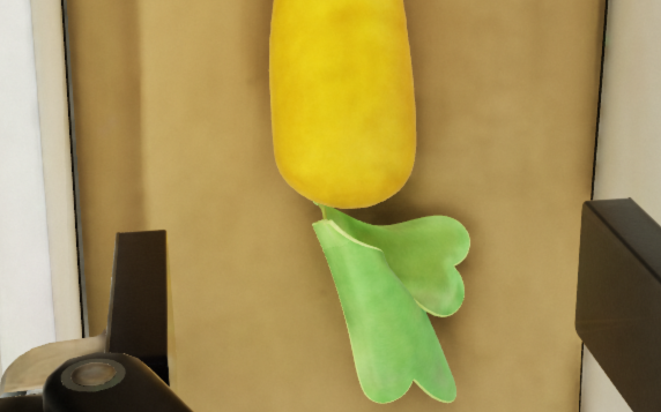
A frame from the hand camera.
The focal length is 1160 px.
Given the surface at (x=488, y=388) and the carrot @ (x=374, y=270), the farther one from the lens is the surface at (x=488, y=388).
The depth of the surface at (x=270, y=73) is 283 mm.
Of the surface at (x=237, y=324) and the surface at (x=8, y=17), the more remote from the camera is the surface at (x=237, y=324).
